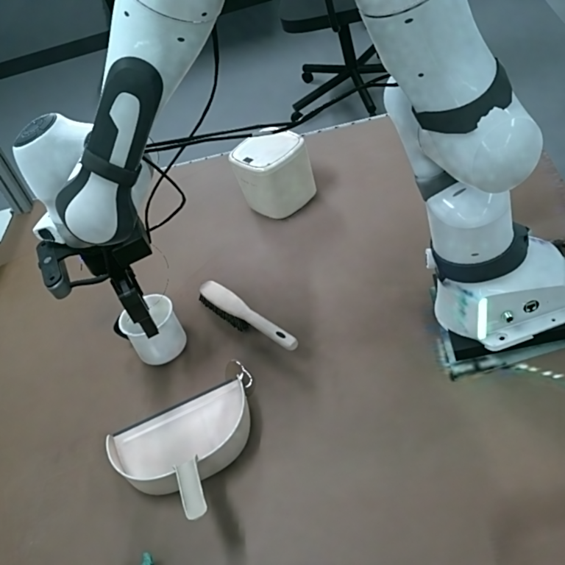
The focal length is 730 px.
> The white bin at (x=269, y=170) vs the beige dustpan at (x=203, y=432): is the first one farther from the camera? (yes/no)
Yes.
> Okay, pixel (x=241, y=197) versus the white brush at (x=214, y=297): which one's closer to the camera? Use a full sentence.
Of pixel (x=241, y=197) and the white brush at (x=214, y=297), the lower depth value goes to the white brush at (x=214, y=297).
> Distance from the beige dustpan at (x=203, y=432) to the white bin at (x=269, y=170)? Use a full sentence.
The actual distance between the white bin at (x=269, y=170) and the beige dustpan at (x=203, y=432) is close to 519 millimeters.
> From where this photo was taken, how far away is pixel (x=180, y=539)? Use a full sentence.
The photo places pixel (x=180, y=539) at a depth of 994 millimeters.
